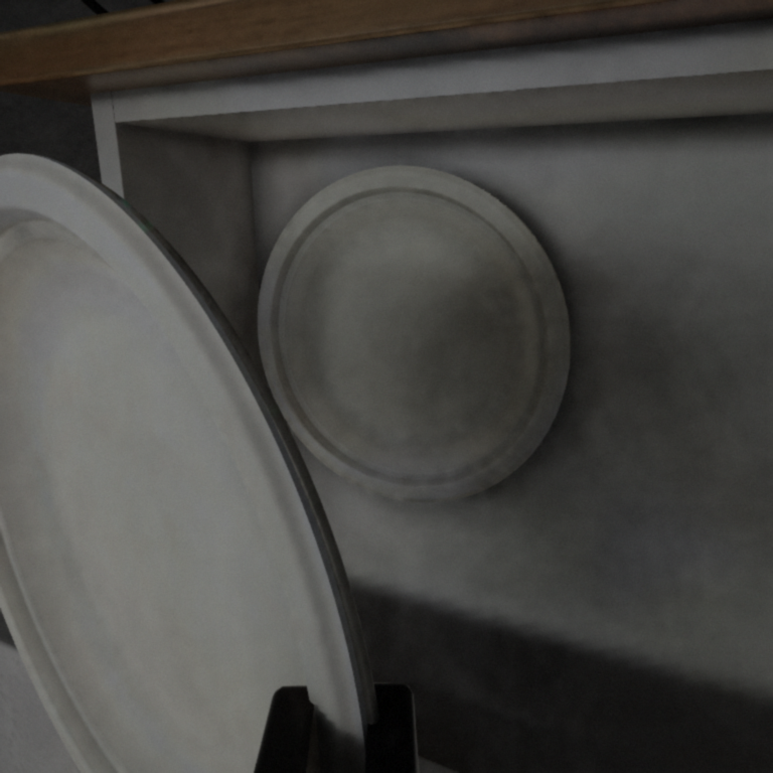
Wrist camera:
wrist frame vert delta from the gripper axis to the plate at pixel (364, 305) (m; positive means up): 0.03
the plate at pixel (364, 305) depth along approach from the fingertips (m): 0.26
